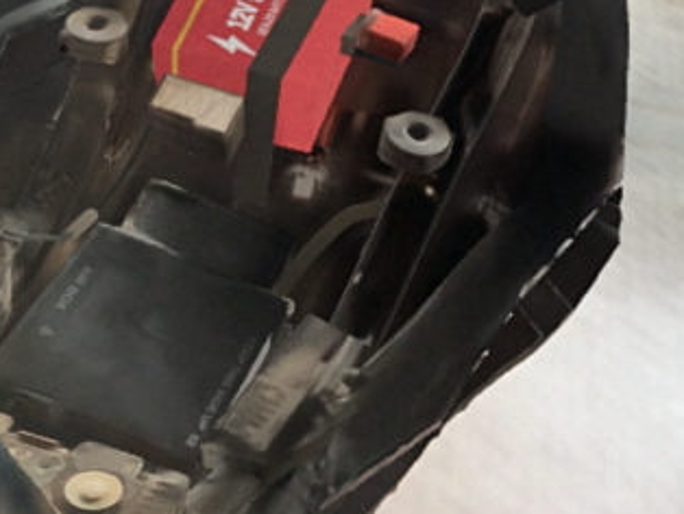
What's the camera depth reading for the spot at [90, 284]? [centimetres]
77.1 centimetres.
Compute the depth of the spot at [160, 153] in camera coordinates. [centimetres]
86.5 centimetres.
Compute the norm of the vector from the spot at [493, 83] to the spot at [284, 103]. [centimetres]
11.7 centimetres.
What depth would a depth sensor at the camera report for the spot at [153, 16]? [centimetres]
88.6 centimetres.
